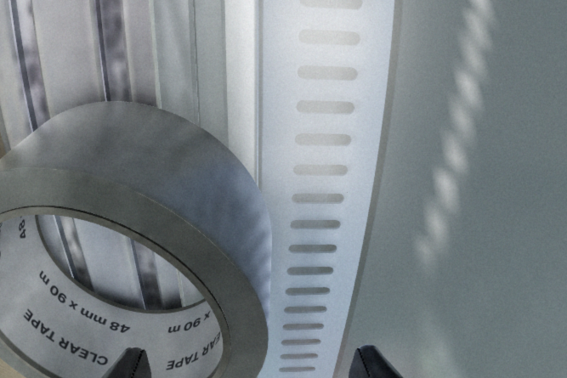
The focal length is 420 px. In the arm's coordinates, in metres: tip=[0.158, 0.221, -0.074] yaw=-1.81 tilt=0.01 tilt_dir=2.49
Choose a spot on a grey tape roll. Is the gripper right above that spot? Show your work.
Grey tape roll: at (12, 267)
Going straight down, the gripper lands at: (250, 344)
Gap right in the picture ≈ -0.081 m
Gap up in the picture ≈ 0.000 m
Picture right, in the arm's axes = (cos(yaw), sin(yaw)) = (cos(-1.81), sin(-1.81)) = (-0.237, -0.972)
Picture up, in the arm's axes = (-sin(yaw), cos(yaw)) = (0.972, -0.237)
Move = gap right × picture right + gap up × picture up = -0.081 × (-0.237, -0.972) + 0.000 × (0.972, -0.237) = (0.019, 0.079) m
Goal = tip + move = (0.158, 0.221) + (0.019, 0.079) = (0.177, 0.300) m
Length of the move = √(0.019² + 0.079²) = 0.081 m
Lined up (within 0.02 m)? 0.081 ≥ 0.02, so no
